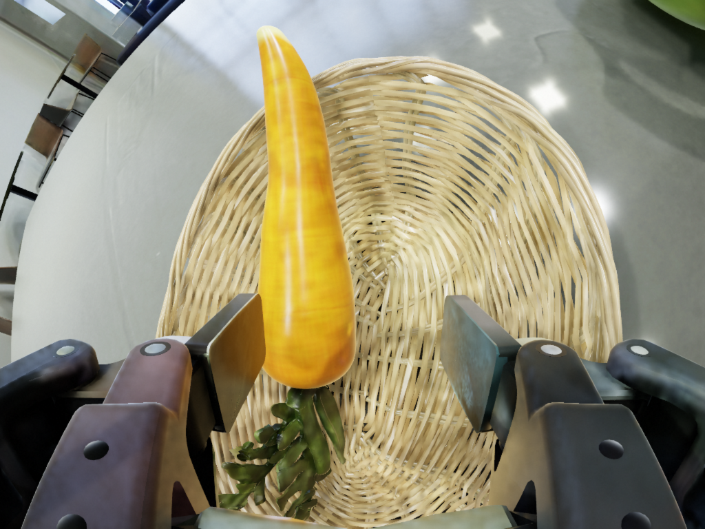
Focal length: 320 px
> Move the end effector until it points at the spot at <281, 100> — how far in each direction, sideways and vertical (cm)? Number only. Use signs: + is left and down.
[2.4, -7.2]
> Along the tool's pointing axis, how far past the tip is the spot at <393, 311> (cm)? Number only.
3.5
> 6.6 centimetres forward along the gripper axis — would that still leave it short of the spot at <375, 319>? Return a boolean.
False
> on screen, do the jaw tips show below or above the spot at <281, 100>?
Below
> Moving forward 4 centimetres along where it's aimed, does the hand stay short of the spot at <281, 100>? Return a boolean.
False
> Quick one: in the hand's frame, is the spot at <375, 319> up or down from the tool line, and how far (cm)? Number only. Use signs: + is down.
1.3
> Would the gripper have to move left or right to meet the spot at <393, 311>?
right
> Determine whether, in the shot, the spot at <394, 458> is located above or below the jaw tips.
Below
